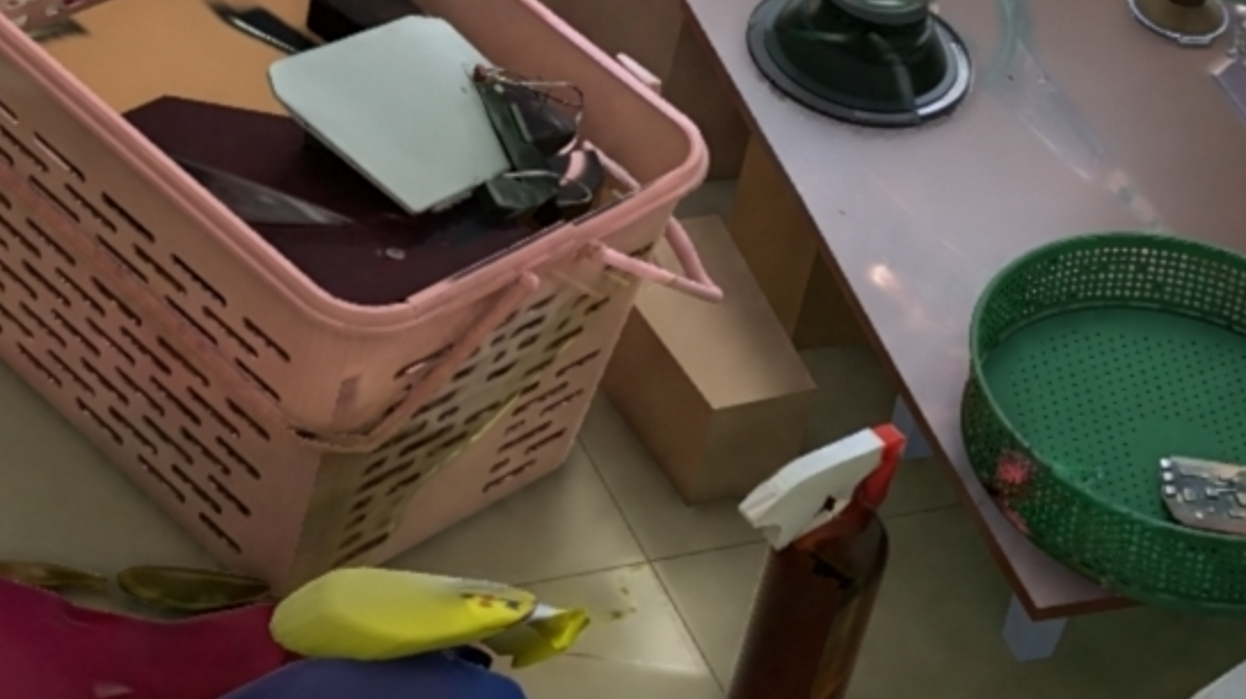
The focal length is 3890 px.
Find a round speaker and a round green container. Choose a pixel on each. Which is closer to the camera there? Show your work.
Round speaker: at (874, 30), depth ≈ 254.7 cm
Round green container: at (1228, 572), depth ≈ 224.2 cm
Depths: 224.2 < 254.7
Answer: round green container
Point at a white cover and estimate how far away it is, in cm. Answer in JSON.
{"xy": [398, 115], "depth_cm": 235.9}
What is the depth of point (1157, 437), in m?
2.358
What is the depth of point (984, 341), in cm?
237.8
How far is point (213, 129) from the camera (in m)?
2.376
